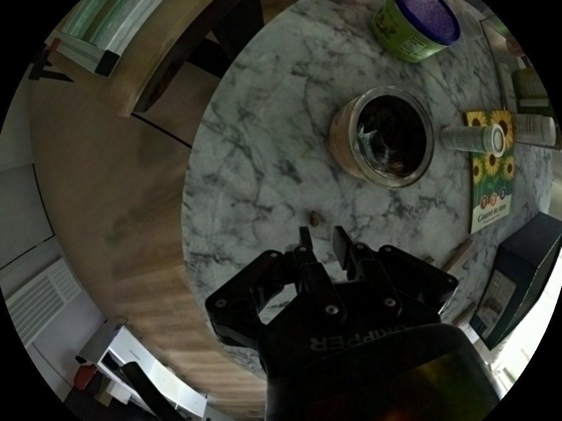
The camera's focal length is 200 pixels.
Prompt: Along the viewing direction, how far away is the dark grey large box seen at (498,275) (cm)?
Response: Depth: 23.3 centimetres.

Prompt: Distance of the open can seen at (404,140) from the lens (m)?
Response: 0.171 metres.

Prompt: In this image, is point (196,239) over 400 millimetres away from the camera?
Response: No

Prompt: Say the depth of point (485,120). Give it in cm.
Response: It's about 16.3 centimetres away.

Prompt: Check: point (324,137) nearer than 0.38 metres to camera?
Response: Yes

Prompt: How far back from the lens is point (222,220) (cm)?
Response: I'd estimate 22.0 centimetres.

